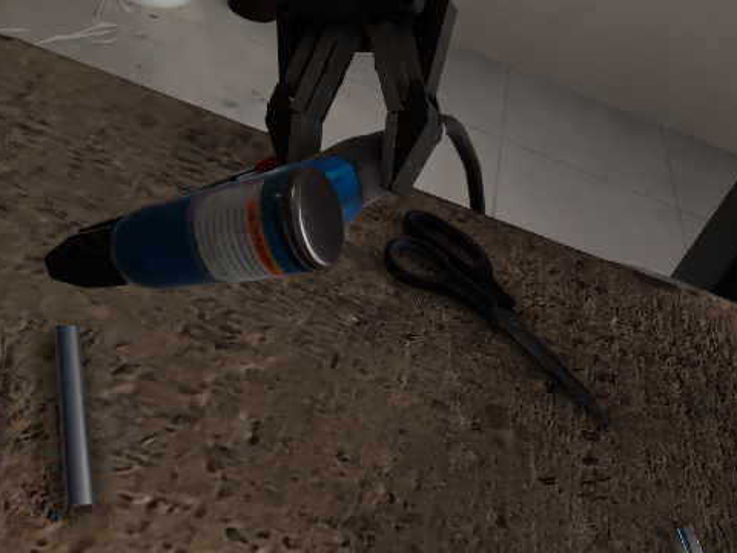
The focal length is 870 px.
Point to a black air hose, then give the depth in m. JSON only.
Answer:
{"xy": [472, 165], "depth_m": 0.704}

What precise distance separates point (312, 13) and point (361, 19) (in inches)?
1.04

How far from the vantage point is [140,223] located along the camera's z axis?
1.223 feet

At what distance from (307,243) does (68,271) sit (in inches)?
5.23

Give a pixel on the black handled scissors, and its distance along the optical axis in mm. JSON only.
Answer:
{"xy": [470, 281], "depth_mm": 649}

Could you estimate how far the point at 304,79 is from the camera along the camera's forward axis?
0.466 meters

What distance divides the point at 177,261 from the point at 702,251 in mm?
980

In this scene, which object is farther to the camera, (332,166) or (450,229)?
(450,229)

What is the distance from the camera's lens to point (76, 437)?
450mm

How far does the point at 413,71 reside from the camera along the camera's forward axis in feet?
1.474

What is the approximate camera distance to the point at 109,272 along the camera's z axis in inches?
15.53

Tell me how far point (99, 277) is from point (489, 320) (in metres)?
0.317

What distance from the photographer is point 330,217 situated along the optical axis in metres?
0.364

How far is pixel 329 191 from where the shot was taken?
36.7cm

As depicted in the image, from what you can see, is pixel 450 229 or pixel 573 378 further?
pixel 450 229

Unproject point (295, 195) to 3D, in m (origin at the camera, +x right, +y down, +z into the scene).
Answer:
(-0.028, -0.031, 0.341)

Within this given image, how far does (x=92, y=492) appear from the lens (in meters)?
0.430

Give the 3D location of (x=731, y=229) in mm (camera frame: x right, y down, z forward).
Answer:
(467, -60, 1112)

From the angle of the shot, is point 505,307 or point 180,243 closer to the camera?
point 180,243
